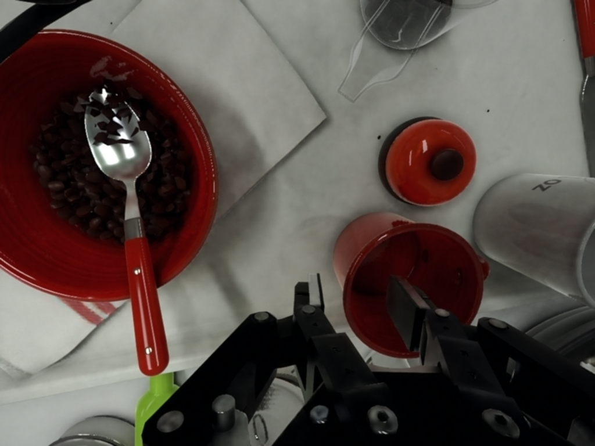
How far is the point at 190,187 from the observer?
0.236m

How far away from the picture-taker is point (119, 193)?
227 mm

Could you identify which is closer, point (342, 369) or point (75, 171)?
point (342, 369)

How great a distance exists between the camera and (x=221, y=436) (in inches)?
2.88

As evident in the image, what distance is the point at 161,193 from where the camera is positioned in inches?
8.97

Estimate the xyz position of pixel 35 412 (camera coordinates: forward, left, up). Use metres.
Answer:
(0.290, 0.257, -0.185)

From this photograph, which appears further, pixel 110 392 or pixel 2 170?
pixel 110 392

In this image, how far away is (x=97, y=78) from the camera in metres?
0.197

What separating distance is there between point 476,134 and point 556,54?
8.4cm

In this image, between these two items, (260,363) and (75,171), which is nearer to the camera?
(260,363)

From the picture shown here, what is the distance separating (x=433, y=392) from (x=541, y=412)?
4.3 cm

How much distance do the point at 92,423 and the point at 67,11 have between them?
342 millimetres

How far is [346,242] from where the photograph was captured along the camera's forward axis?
228mm

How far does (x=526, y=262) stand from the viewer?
0.210 metres

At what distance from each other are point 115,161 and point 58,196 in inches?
2.04

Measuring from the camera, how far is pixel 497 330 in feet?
0.363

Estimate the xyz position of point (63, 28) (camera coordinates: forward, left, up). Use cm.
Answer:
(21.5, 17.0, 14.1)

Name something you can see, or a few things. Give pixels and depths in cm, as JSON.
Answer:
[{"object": "red handled spoon", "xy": [147, 330], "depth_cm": 18.2}, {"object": "dark beans", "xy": [158, 182], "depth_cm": 23.2}, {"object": "orange round timer", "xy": [443, 157], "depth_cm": 20.2}]
